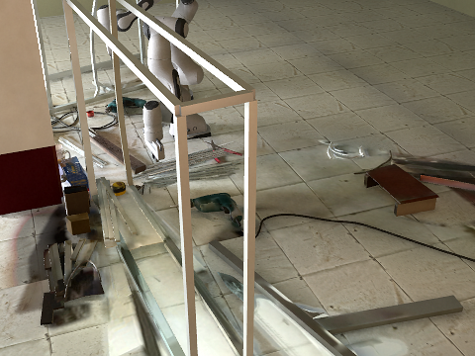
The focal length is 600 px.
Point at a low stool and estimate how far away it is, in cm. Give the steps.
Location: (394, 179)
Endpoints: (368, 170), (425, 211)
Apparent span = √((425 − 368)² + (211 − 170)²) = 70 px
Real span ≈ 31.0 cm
Depth = focal length × real span / apparent span = 600 × 31.0 / 70 = 265.7 cm
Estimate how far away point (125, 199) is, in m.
2.655
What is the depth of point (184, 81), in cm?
306.4
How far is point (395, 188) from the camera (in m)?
2.585
